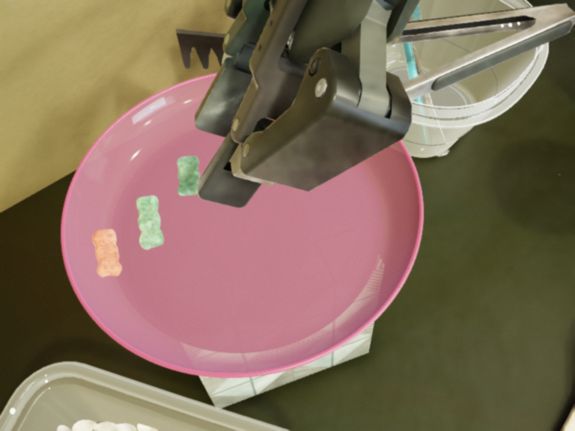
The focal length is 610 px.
> From this vantage point, how far off is the orange sweet near (108, 238)? [metres]
Close to 0.319 m.
> From this vantage point, how far off is the pale green sweet near (150, 227)? [metres]
Close to 0.323 m.
> From this vantage point, how far off is the spot at pixel (563, 364)? [metres]
Close to 0.412 m.
